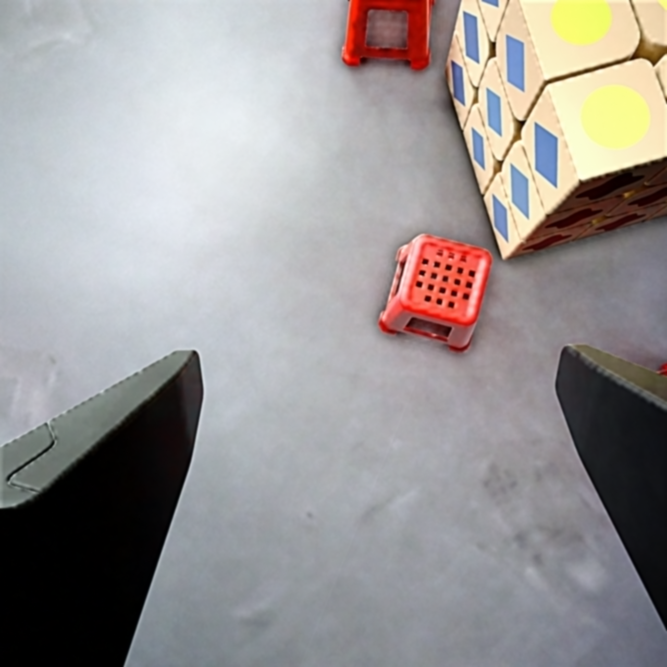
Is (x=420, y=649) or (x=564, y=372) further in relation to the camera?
(x=420, y=649)

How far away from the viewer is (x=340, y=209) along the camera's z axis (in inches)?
9.63

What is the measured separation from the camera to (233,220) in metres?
0.25

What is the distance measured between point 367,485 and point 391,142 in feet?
0.48

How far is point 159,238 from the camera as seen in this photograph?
0.813 ft

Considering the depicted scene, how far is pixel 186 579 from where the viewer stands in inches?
9.06

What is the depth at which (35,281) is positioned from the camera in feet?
0.82

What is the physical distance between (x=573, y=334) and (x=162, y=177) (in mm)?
189

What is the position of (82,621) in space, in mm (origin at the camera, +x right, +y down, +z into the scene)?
(-30, 35, 68)

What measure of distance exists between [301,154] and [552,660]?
0.23 metres

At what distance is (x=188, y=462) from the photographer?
10.0cm

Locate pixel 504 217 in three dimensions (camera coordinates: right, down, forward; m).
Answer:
(0.067, -0.045, 0.220)

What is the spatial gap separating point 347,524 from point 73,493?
17.8 centimetres

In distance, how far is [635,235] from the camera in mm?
236

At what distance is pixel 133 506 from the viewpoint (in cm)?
7.9

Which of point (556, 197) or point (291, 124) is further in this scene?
point (291, 124)

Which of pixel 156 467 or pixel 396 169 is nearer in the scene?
pixel 156 467

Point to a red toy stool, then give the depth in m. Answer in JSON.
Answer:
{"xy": [459, 315], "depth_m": 0.197}
